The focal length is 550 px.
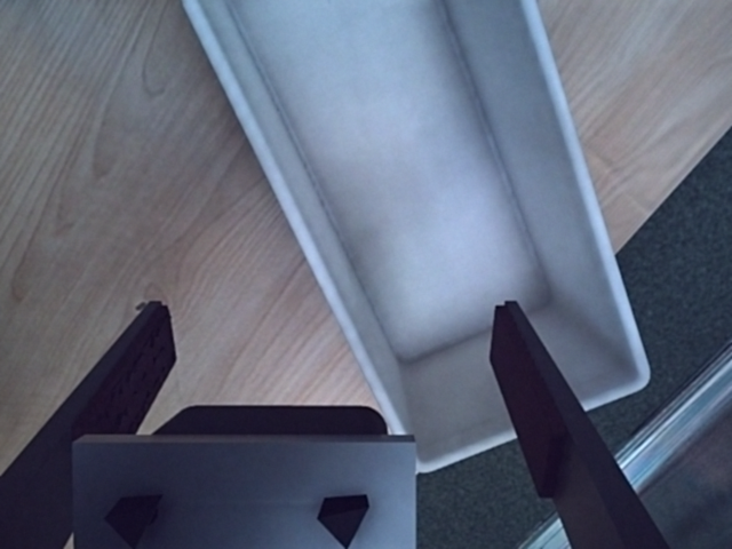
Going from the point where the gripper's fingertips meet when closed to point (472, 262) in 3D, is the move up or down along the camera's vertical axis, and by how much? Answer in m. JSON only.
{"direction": "up", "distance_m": 0.024}

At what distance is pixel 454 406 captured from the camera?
0.251 meters

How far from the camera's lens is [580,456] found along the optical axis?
103 mm

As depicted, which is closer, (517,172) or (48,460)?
(48,460)

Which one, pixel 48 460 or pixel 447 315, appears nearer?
pixel 48 460

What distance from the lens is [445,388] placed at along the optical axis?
0.268 metres

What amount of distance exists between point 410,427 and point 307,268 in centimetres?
10.6

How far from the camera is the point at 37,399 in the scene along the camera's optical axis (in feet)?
1.022

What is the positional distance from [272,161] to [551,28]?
175mm

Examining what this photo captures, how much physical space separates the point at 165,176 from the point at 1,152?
0.264ft

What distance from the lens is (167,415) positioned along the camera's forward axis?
31.9 centimetres

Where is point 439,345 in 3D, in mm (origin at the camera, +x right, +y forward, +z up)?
(41, 306, -40)

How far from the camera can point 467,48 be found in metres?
0.254

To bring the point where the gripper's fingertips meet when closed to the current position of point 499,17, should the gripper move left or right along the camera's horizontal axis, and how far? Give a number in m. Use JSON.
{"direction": "right", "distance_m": 0.059}

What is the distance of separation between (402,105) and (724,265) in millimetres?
991

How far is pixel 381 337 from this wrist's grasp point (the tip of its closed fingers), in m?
0.116

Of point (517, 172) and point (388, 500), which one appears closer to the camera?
point (388, 500)

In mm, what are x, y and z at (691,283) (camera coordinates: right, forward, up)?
(606, 1019, -16)

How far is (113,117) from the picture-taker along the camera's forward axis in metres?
0.274

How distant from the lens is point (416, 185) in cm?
27.7

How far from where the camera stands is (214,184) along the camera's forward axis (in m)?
0.285

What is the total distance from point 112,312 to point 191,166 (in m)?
0.093

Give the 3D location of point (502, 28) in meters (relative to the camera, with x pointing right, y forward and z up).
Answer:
(0.051, 0.204, 0.092)

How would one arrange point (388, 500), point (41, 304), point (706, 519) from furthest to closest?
point (706, 519), point (41, 304), point (388, 500)

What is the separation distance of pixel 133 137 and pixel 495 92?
179mm

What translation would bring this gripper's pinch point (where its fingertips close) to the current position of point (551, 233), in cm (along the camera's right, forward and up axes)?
(9.5, 8.8, 3.6)

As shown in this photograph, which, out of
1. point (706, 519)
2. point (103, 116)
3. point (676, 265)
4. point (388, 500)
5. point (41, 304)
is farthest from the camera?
point (706, 519)
